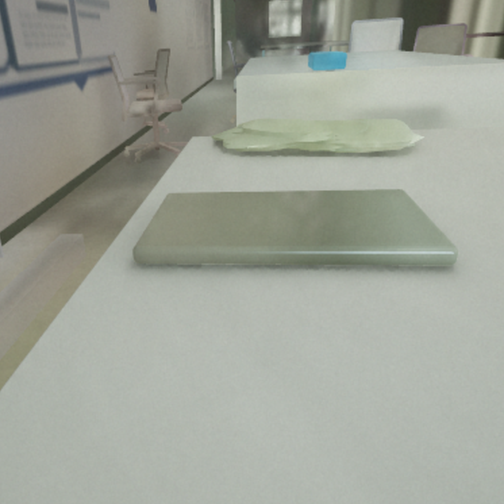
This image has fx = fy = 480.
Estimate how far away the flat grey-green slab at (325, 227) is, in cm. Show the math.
Physical size: about 19.4 cm
Edges: (145, 227), (439, 227)
Apparent size = 439 - 145 = 294 px
Depth = focal length * physical size / apparent size = 480 * 19.4 / 294 = 31.7 cm
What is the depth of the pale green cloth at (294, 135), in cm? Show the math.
Physical size: about 26.5 cm
Edges: (212, 135), (420, 135)
Apparent size = 420 - 212 = 208 px
Depth = focal length * physical size / apparent size = 480 * 26.5 / 208 = 61.2 cm
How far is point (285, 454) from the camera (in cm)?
16.4
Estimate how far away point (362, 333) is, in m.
0.229
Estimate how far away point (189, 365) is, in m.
0.213
